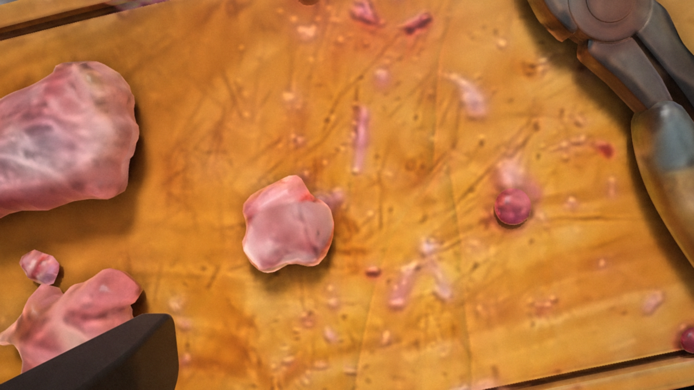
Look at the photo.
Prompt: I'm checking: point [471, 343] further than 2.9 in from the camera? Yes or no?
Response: Yes.

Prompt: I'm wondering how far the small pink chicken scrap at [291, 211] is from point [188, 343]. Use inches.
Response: About 2.5 in.

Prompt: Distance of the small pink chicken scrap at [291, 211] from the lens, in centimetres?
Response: About 16.5 cm.

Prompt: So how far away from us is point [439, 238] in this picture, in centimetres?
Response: About 18.0 cm.

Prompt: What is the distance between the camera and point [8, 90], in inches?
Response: About 7.2 in.

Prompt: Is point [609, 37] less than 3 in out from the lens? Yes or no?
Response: No.

